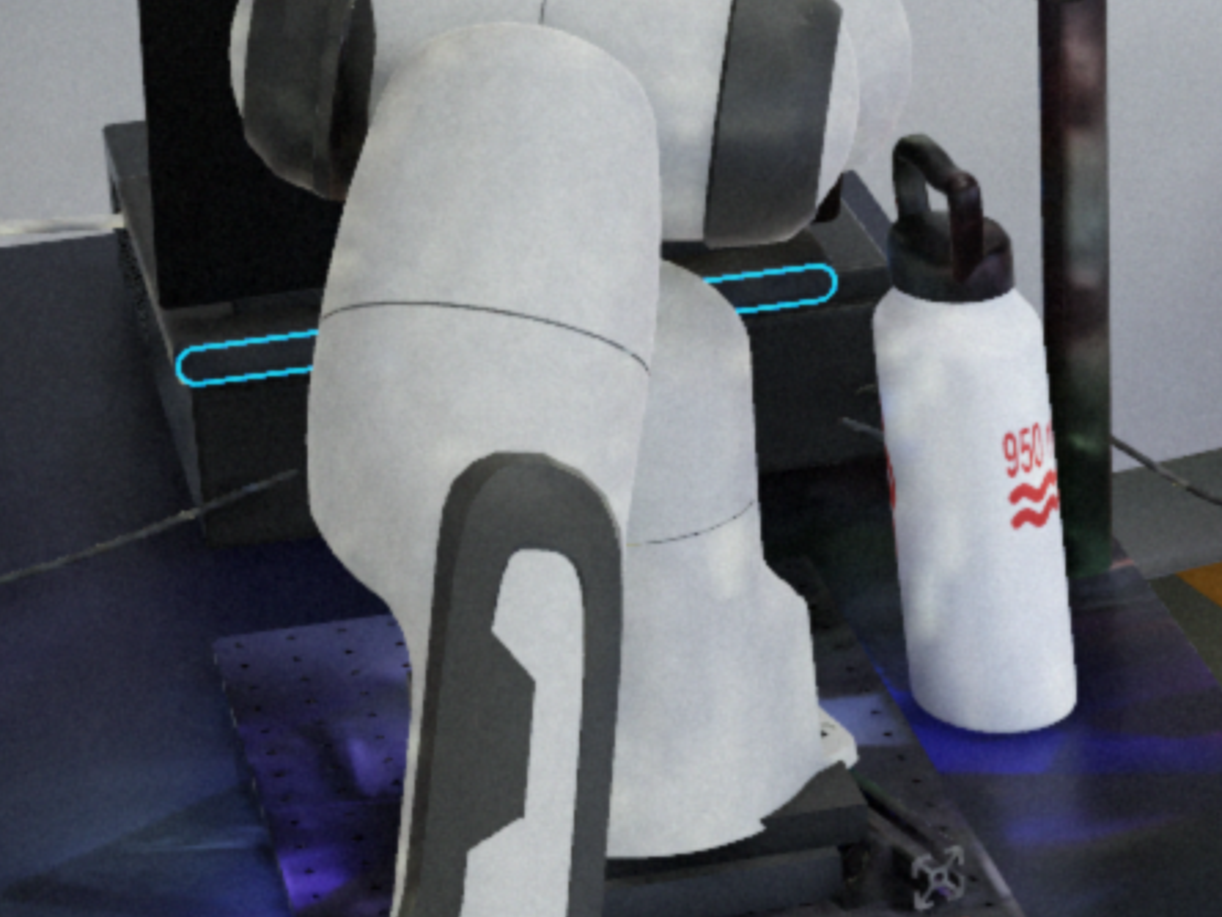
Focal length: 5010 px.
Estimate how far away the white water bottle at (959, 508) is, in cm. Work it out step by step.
Physical size ≈ 7.8 cm
Endpoints: (893, 515), (1057, 499)
Size in the image = √((1057 − 893)² + (515 − 499)²) = 165 px
Distance from the camera = focal length × physical size / size in the image = 5010 × 7.8 / 165 = 236.8 cm
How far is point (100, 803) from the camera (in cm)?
234.1
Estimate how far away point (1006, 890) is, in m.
2.18
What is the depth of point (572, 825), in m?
1.53
